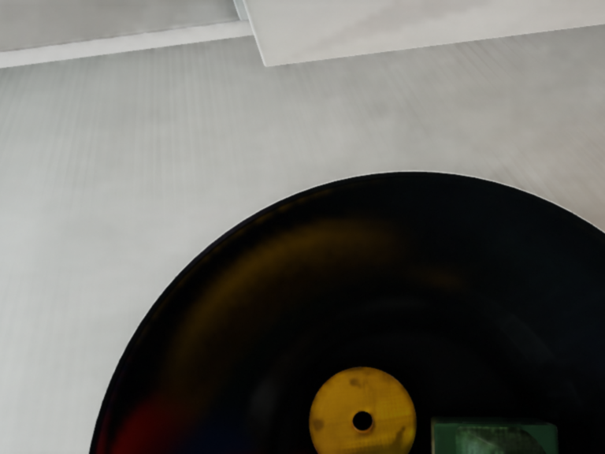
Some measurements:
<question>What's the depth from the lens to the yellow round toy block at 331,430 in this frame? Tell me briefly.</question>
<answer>I'd estimate 0.22 m.</answer>
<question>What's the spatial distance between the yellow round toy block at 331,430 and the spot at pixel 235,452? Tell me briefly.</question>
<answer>My estimate is 0.03 m.</answer>
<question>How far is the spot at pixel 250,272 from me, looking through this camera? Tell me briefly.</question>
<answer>Roughly 0.21 m from the viewpoint.</answer>
